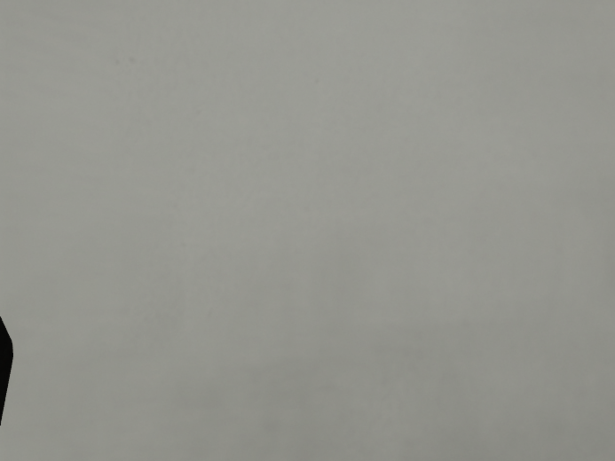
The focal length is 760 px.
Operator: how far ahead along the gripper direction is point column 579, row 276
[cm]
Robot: 11.1 centimeters
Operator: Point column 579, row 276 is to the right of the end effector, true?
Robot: Yep
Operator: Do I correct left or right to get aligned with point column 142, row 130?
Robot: Left
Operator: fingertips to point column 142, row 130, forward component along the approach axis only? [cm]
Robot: 17.2 centimeters
